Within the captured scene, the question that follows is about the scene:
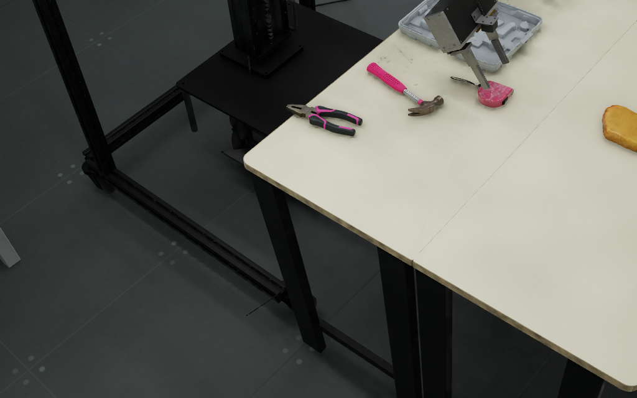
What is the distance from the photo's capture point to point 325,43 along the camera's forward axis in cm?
236.0

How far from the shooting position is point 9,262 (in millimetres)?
2296

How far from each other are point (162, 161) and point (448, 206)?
136.6cm

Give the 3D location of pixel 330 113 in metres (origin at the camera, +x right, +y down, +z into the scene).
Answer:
(0.022, -0.167, 1.565)

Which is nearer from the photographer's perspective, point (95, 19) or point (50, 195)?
point (50, 195)

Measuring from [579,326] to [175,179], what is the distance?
1.55m

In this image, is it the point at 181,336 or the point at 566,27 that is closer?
the point at 566,27

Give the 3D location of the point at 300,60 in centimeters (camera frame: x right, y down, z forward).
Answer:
(-5.3, -40.1, 231.7)

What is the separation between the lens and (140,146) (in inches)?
102.75

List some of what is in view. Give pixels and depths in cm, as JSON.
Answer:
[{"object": "hammer", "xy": [424, 109], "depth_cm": 155.1}, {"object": "pink tape measure", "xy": [498, 92], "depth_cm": 156.8}]

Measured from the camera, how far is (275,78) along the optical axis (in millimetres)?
2268

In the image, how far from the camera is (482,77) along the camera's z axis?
1.50m

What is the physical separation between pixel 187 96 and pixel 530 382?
1214mm

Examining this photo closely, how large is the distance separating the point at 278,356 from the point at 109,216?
2.380 feet

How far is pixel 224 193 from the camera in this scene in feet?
8.04

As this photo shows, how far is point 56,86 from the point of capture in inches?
111.86

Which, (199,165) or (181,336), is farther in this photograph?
(199,165)

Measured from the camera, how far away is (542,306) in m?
1.26
